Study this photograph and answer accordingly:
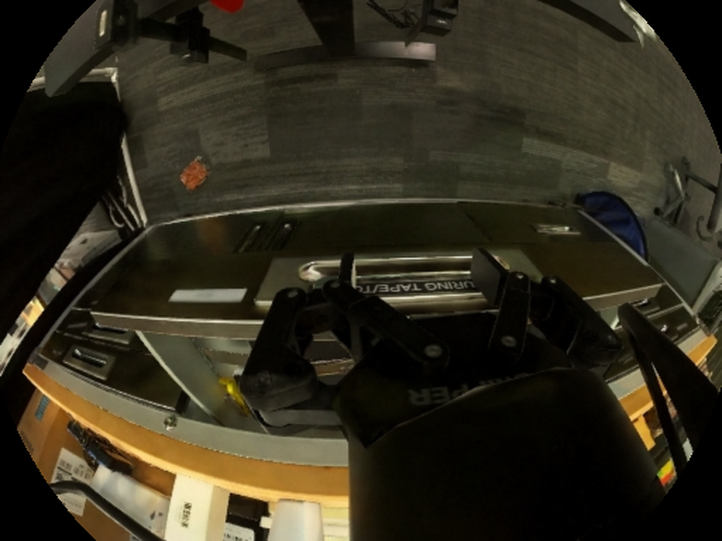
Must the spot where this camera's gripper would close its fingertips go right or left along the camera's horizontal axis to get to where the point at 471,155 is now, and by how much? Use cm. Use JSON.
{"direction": "right", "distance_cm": 40.0}

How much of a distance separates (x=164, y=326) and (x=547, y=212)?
1.062 metres

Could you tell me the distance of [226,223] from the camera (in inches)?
29.88

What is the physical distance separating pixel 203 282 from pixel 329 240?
0.461 meters

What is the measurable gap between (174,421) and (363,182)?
93.8cm

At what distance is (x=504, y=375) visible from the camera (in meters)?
0.066

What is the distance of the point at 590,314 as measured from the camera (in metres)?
0.081

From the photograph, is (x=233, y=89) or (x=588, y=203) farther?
(x=588, y=203)

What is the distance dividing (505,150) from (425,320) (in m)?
1.083

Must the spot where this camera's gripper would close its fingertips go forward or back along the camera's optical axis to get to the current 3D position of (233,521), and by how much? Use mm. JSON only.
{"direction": "forward", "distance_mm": 115}

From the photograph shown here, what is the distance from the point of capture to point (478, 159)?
0.902 metres

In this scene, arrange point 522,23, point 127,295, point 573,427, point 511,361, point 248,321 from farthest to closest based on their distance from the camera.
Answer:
point 522,23 > point 127,295 > point 248,321 > point 511,361 > point 573,427

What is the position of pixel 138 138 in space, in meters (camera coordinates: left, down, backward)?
(1.004, -0.596, -0.769)

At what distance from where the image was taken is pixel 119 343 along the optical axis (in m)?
0.337

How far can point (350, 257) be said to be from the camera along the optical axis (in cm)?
14.6

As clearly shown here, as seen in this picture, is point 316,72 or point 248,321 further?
point 316,72

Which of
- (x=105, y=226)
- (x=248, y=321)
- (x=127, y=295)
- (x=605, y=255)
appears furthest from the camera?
(x=105, y=226)

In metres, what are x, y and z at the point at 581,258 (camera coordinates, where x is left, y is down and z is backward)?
(-0.208, -0.011, -0.184)

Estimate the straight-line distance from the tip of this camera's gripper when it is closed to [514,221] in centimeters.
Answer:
68.9

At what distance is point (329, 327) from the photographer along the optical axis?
117 millimetres

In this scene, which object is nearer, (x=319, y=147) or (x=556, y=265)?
(x=556, y=265)

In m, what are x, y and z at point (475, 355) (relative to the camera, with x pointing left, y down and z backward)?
(-0.037, 0.027, -0.075)

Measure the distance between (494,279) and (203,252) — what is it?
688 mm

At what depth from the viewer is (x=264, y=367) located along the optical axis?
72 millimetres

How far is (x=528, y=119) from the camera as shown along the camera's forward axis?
781 millimetres

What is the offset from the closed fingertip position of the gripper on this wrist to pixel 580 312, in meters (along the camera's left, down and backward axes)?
(-0.060, 0.027, 0.085)

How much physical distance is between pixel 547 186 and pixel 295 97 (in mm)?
1130
